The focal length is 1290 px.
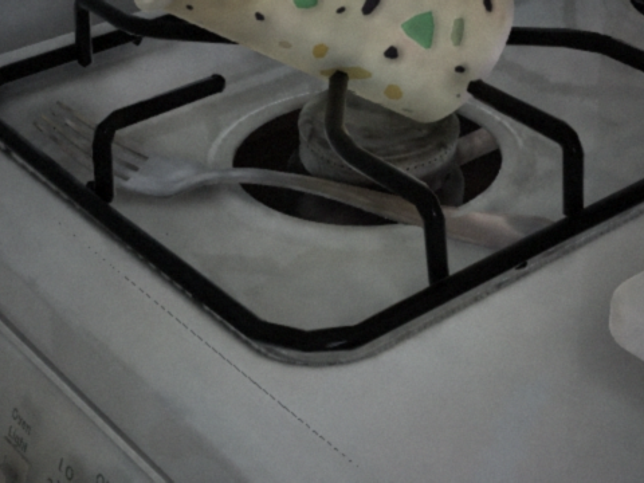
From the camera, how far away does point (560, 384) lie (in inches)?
13.16

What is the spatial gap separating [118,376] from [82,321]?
2.4 centimetres

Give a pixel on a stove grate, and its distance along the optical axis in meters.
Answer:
[491, 266], 0.380 meters

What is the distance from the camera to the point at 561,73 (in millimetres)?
548

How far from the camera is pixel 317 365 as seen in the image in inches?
13.63

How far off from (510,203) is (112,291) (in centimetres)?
15.4

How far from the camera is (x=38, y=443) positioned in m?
0.389

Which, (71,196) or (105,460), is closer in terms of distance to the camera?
(105,460)

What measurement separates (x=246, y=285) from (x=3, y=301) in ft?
0.253

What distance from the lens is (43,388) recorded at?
38.6 centimetres

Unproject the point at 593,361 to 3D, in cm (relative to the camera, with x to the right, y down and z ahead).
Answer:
(7.2, 3.2, 34.2)

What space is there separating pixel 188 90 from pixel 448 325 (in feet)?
0.418

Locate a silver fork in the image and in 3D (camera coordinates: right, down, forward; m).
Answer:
(183, 177), at (-0.051, -0.023, 0.477)

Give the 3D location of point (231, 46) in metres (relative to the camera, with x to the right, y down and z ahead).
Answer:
(-0.039, -0.085, 0.561)

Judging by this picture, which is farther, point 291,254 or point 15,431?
point 291,254

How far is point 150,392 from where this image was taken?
348mm

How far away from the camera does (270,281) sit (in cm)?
42.4

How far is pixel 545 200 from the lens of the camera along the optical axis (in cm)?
46.0

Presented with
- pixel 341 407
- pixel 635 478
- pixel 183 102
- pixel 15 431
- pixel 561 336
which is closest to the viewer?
pixel 635 478
